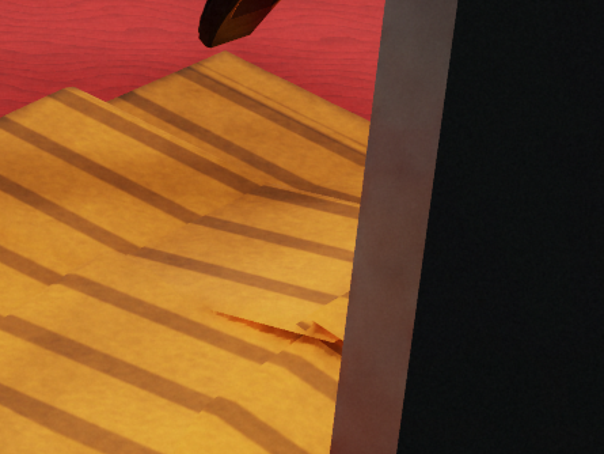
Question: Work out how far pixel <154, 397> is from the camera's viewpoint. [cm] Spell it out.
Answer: eighty-two centimetres

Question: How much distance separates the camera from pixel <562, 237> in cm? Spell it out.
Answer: thirty-seven centimetres

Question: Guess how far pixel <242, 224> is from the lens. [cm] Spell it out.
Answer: ninety centimetres

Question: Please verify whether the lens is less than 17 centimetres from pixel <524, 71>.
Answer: no

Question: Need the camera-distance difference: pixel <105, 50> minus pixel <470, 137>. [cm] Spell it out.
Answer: sixty-six centimetres

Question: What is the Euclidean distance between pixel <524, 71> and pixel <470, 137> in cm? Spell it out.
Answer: one centimetre

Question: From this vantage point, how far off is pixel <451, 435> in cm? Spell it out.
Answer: thirty-eight centimetres

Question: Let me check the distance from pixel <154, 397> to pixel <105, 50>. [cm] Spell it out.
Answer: twenty-three centimetres

